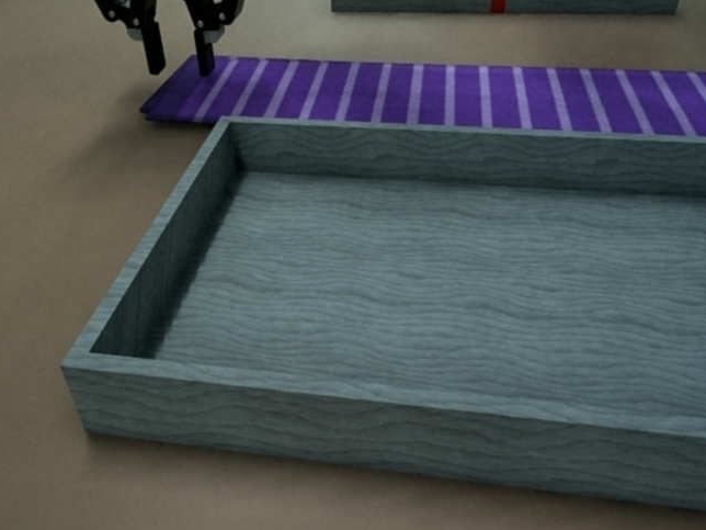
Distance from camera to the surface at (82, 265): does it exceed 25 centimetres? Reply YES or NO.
YES
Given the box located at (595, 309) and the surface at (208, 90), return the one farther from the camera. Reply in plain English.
The surface at (208, 90).
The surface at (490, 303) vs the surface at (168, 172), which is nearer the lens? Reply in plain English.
That would be the surface at (490, 303).
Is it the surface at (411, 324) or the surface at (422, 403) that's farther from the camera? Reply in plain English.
I think the surface at (411, 324).
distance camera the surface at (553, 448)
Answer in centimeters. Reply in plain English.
That's 23.6 centimetres.
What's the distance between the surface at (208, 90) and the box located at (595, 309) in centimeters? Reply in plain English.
33.7 centimetres
